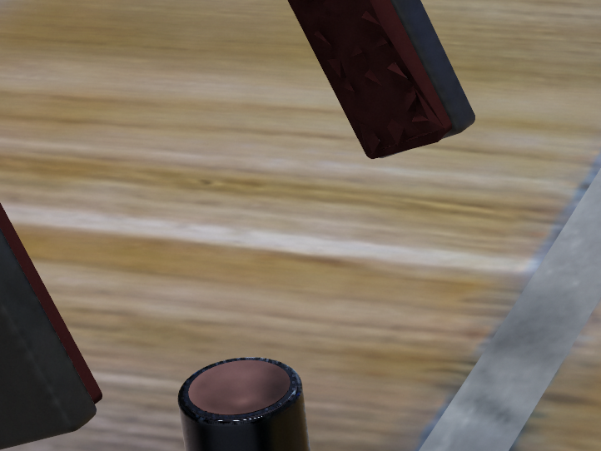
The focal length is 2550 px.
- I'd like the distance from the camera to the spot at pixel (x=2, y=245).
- about 31.8 centimeters
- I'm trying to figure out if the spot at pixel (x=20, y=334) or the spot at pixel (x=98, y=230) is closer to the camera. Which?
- the spot at pixel (x=20, y=334)
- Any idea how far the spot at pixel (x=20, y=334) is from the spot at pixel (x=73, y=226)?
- about 28.5 centimeters
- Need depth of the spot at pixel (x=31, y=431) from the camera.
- about 32.5 centimeters
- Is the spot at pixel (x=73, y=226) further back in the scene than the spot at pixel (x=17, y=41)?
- nope
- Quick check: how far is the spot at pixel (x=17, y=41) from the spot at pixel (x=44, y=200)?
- about 10.1 centimeters
